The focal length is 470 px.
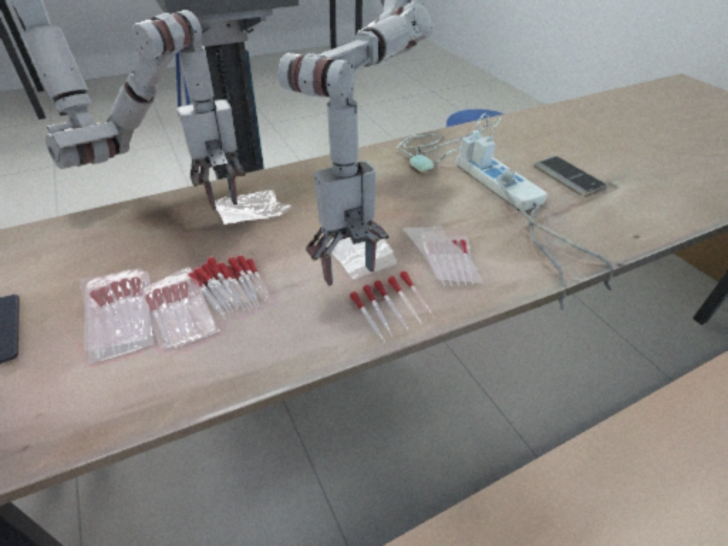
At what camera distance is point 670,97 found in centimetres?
150.4

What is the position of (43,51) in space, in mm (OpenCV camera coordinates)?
(-578, -398, 855)

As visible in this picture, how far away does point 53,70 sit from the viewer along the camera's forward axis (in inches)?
34.04

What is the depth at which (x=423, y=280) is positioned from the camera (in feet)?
2.830

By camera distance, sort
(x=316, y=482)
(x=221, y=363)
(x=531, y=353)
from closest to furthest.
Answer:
(x=221, y=363) < (x=316, y=482) < (x=531, y=353)

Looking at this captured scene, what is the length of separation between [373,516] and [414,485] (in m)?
0.143

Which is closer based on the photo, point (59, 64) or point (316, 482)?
point (59, 64)

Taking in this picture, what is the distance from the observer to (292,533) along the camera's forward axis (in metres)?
1.229

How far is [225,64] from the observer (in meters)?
1.279

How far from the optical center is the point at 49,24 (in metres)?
0.863

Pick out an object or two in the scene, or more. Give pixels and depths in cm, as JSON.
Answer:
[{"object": "translucent plastic bag", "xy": [435, 245], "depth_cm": 89.8}, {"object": "clear plastic bag", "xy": [263, 201], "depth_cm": 100.6}]

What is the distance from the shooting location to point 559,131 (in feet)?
4.307

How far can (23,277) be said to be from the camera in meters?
0.846

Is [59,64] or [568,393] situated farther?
[568,393]

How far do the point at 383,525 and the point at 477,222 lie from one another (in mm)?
832

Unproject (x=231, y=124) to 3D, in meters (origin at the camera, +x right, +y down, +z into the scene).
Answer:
(-0.234, -0.262, 0.837)

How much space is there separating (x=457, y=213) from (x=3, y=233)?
915 millimetres

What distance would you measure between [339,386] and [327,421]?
13.2cm
